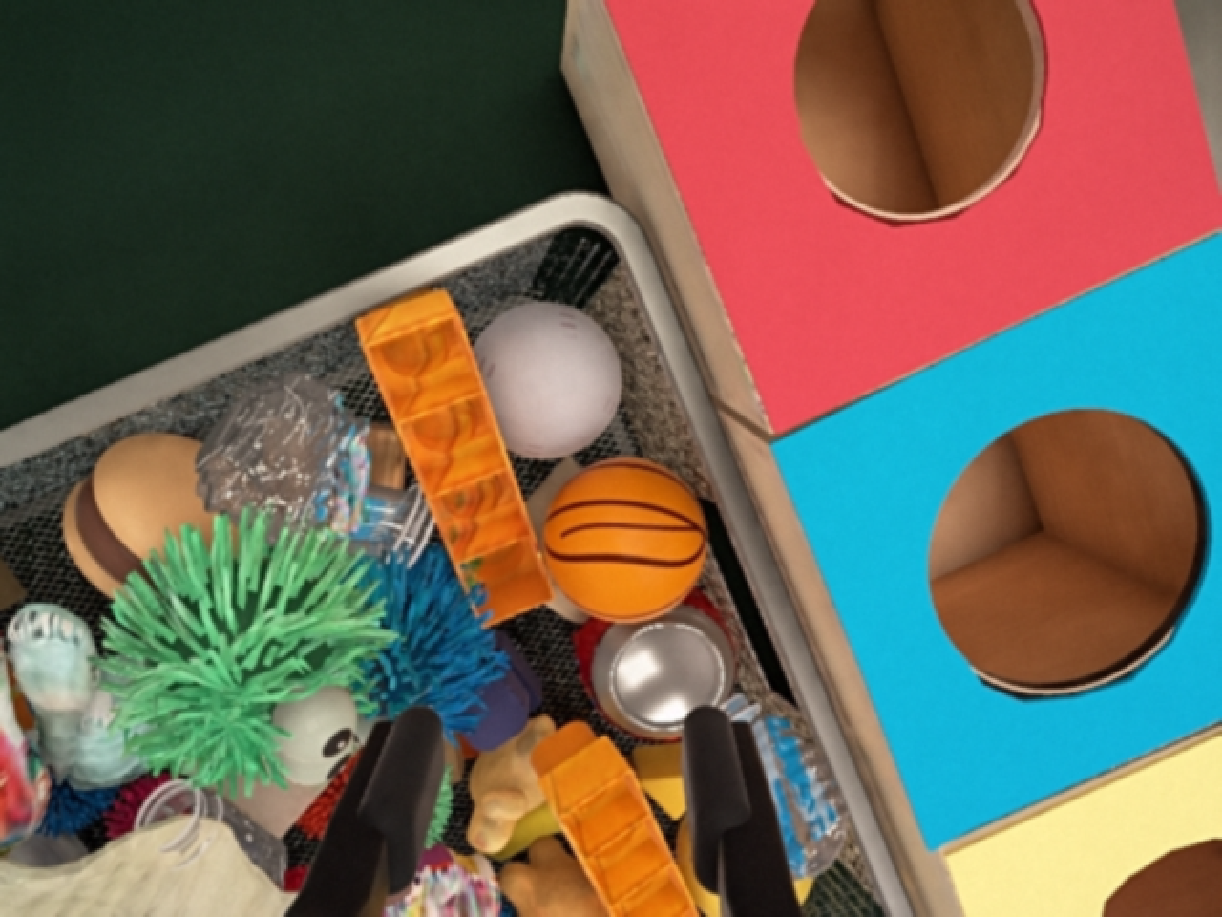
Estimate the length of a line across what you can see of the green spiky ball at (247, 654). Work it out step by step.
Actual size ≈ 8.8 cm
Edges: (112, 609), (364, 693)
Apparent size = √((364 − 112)² + (693 − 609)²) = 266 px
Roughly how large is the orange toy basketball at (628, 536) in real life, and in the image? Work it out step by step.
Actual size ≈ 5.8 cm
Edges: (567, 598), (683, 482)
Apparent size = √((683 − 567)² + (598 − 482)²) = 164 px
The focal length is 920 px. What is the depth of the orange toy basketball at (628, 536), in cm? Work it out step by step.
Distance = focal length × actual size ÷ apparent size = 920 × 5.8 ÷ 164 = 32.5 cm
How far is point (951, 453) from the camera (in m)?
0.242
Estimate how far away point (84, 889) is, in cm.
32.0
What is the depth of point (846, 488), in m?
0.242
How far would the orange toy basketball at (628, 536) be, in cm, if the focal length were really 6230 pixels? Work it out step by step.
Distance = focal length × actual size ÷ apparent size = 6230 × 5.8 ÷ 164 = 220.3 cm
